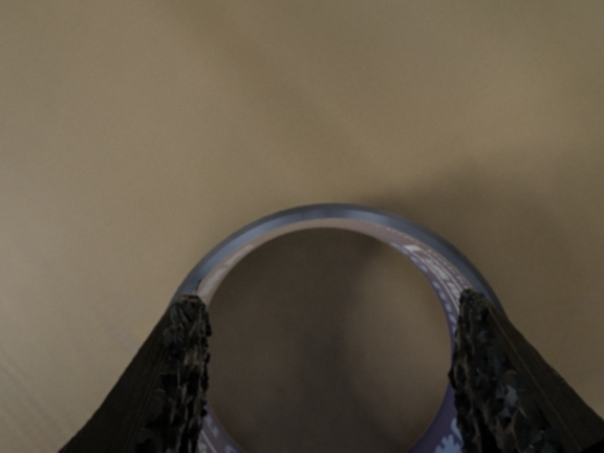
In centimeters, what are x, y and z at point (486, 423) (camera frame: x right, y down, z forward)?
(2.8, 3.0, 9.9)

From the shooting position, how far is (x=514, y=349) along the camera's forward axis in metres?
0.10

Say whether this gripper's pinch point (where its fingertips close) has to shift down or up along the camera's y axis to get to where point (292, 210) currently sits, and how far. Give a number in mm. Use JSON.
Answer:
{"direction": "up", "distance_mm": 20}

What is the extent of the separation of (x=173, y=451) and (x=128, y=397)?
11 mm

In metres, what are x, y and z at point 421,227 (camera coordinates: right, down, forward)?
(0.027, 0.000, 0.145)

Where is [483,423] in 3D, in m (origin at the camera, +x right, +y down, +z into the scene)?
(0.029, 0.031, 0.103)

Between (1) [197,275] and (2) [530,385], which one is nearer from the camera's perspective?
(2) [530,385]

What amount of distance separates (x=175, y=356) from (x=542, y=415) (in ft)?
0.17

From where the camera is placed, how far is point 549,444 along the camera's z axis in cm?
7.8

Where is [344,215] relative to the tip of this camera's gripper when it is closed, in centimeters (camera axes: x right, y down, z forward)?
(0.5, -1.9, 2.8)

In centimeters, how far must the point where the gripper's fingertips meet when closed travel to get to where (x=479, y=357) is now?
2.8

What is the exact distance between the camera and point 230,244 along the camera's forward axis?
0.14 metres

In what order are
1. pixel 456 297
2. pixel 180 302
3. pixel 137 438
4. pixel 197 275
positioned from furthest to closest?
pixel 456 297
pixel 197 275
pixel 180 302
pixel 137 438

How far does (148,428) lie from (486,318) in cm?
5.5

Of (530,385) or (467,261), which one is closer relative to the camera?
(530,385)

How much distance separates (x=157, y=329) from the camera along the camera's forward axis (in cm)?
10.0

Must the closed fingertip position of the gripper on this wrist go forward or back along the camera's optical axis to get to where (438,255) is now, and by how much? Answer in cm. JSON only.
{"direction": "forward", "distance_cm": 3.0}

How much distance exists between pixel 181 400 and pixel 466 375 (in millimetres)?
50

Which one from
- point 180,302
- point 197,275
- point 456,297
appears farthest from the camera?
point 456,297

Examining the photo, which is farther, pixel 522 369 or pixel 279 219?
pixel 279 219

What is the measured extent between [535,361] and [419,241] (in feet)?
0.18

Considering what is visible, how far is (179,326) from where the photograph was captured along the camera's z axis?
0.320ft

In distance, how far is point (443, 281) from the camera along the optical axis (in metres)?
0.17

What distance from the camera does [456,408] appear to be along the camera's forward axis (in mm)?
116

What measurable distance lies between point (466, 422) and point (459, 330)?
0.051 ft

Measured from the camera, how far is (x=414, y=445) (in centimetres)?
19.4

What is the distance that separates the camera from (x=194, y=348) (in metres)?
0.10
